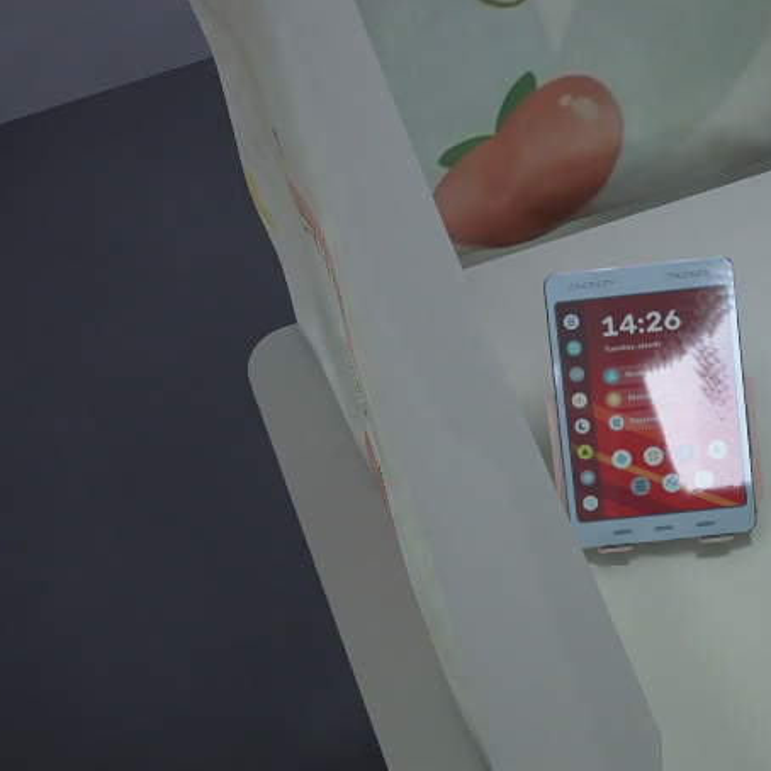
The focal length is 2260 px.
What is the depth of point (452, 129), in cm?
172.3
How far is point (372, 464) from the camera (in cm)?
164.8
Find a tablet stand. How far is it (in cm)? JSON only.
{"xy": [754, 422], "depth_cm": 161.9}
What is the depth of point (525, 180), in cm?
179.9
